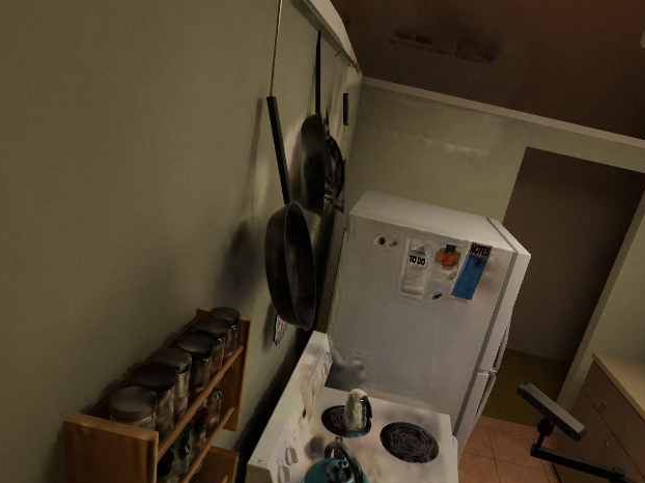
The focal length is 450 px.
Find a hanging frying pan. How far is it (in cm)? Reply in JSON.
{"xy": [293, 266], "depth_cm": 105.7}
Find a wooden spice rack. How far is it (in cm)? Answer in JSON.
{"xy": [108, 481], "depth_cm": 49.6}
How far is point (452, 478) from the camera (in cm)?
155.2
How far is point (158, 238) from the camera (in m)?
0.580
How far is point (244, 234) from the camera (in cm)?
92.1
